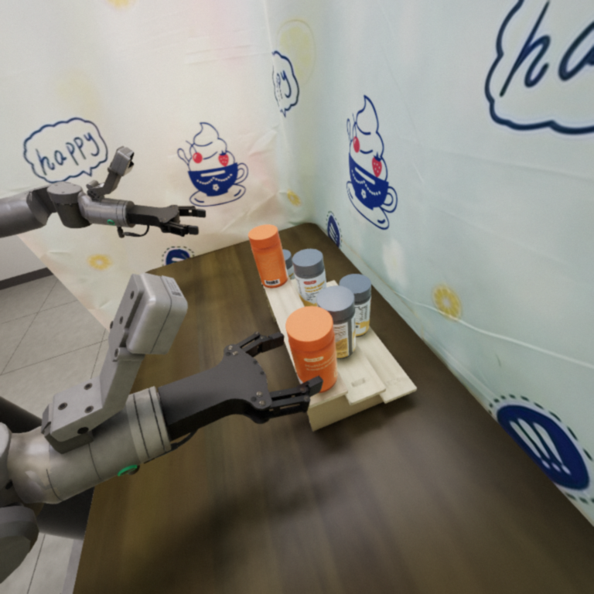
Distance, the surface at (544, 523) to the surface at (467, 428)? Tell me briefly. I get 11.4 centimeters.
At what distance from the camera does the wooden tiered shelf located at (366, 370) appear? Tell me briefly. It's about 40.0 centimeters away.
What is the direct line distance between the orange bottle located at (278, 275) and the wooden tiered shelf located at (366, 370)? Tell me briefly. About 22.3 centimeters.
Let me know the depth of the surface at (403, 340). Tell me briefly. It's roughly 52.7 centimeters from the lens.
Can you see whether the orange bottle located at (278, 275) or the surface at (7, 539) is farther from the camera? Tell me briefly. I think the orange bottle located at (278, 275).
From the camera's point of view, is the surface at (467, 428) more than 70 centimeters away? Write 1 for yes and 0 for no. 0
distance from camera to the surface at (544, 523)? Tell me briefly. 31.4 centimeters from the camera.
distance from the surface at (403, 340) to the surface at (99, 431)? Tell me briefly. They're about 48.2 centimeters apart.
